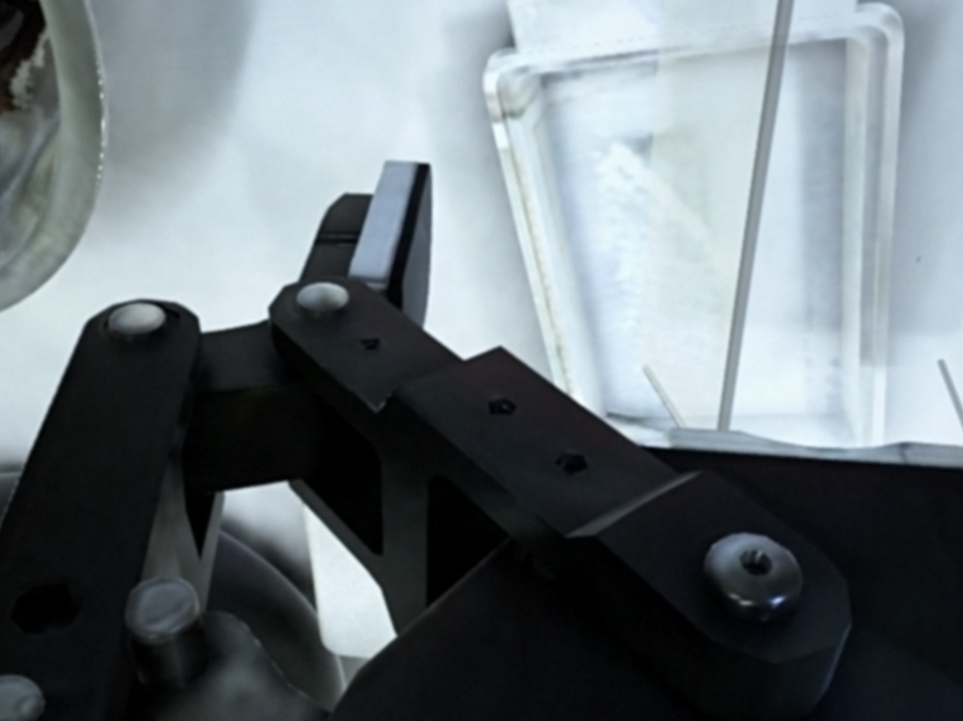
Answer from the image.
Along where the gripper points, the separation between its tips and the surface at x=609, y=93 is 11.9 cm.
